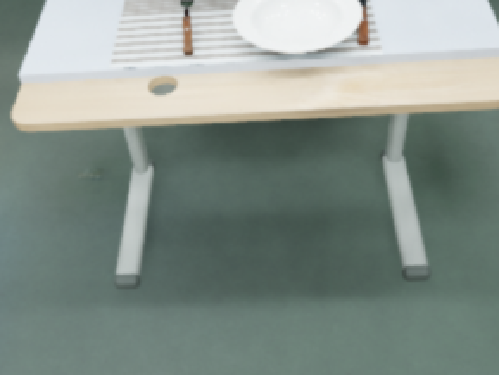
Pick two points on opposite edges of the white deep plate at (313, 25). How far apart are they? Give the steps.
Real span ≈ 21.3 cm
Edges: (233, 15), (362, 15)
Apparent span = 362 - 233 = 129 px
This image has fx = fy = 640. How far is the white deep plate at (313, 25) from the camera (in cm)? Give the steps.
Distance = focal length * real span / apparent span = 640 * 21.3 / 129 = 105.7 cm
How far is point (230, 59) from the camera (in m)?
1.06
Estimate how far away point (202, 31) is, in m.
1.12
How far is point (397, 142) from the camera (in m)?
1.69
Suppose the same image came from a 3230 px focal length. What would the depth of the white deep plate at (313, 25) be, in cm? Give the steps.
Distance = focal length * real span / apparent span = 3230 * 21.3 / 129 = 533.3 cm
